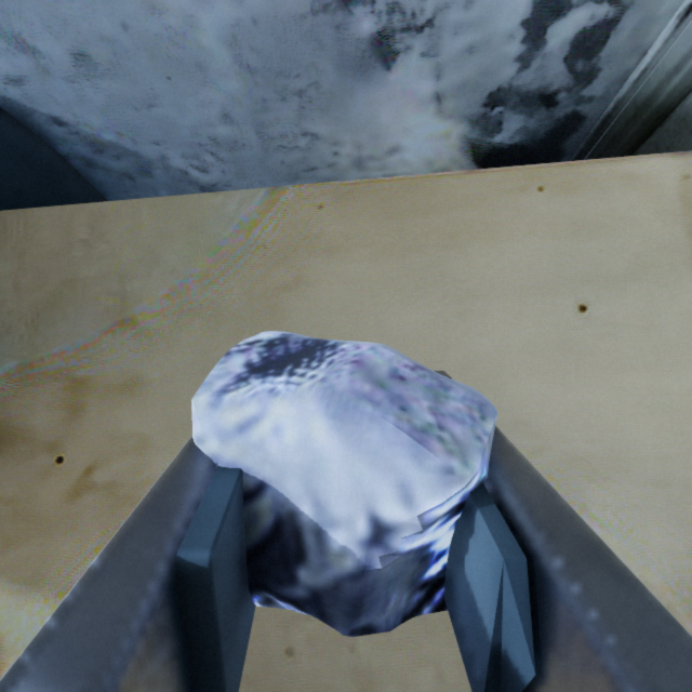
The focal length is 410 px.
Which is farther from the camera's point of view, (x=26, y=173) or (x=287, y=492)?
(x=26, y=173)

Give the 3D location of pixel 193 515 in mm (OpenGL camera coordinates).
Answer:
(-15, -16, -39)

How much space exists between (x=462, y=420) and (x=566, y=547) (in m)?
0.016

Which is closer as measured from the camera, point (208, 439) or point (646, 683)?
point (646, 683)

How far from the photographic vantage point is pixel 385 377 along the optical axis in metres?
0.050

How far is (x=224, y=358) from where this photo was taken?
55mm

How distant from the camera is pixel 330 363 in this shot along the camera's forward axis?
0.052 meters

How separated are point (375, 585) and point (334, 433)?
0.017 metres

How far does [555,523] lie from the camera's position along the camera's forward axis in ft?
0.121

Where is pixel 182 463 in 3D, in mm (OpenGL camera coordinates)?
(-18, -13, -46)

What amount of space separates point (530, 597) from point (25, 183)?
50.5cm

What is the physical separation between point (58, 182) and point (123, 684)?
20.86 inches

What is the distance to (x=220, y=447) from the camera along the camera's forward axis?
0.047m

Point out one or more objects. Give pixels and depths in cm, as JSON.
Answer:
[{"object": "paper ball", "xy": [366, 452], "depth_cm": 4.3}]

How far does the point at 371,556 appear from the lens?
0.041 metres

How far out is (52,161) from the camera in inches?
16.73

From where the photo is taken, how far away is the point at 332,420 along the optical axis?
1.76 inches
